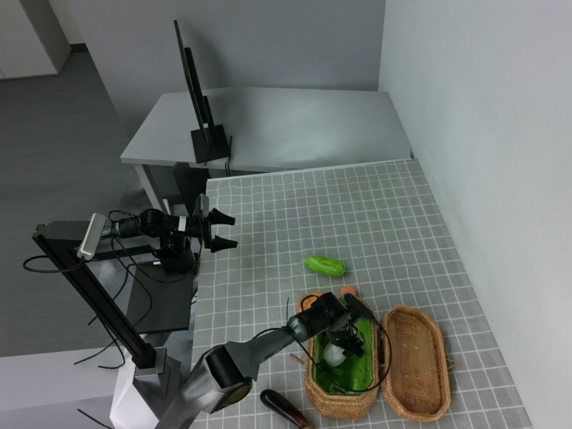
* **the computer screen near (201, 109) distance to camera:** 5.2 feet.
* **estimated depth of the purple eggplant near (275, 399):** 3.3 feet.
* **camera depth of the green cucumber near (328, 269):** 4.1 feet.
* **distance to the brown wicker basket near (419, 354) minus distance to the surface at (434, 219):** -1.1 feet.
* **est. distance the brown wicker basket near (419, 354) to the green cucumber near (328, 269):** 1.1 feet.
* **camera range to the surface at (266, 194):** 5.0 feet.
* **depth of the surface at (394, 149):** 5.4 feet.
